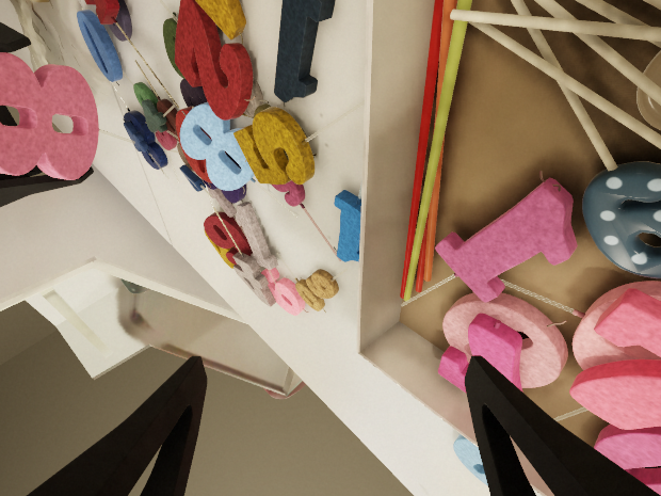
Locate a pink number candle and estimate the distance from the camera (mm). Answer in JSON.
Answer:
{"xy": [61, 95], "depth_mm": 208}

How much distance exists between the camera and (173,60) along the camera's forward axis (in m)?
0.319

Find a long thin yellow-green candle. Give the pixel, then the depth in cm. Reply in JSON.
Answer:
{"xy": [446, 92], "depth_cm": 15.1}

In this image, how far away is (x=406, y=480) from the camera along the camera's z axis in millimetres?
538

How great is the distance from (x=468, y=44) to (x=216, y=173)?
23.6 centimetres

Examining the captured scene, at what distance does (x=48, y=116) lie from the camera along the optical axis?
20.3 cm

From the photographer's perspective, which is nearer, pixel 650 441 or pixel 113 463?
pixel 113 463

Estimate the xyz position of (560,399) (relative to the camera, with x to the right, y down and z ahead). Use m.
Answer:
(0.141, 0.093, 0.230)

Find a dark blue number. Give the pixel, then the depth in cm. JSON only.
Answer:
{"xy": [293, 45], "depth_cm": 20.8}

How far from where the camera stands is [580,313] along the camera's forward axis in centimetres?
17.9

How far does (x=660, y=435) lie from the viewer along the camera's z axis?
0.180 meters

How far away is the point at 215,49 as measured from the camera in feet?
0.856

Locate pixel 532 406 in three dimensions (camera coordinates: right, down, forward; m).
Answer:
(0.053, 0.041, 0.097)

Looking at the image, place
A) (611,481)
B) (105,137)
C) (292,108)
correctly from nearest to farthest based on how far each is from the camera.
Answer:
(611,481)
(292,108)
(105,137)

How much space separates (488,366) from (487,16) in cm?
11.2

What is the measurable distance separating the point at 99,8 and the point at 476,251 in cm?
37.7

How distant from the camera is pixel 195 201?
0.511m

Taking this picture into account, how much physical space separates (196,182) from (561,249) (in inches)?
13.80

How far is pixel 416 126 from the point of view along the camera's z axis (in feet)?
0.595

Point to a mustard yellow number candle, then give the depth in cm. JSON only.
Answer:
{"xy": [213, 0], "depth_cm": 22.8}

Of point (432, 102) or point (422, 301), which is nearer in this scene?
point (432, 102)
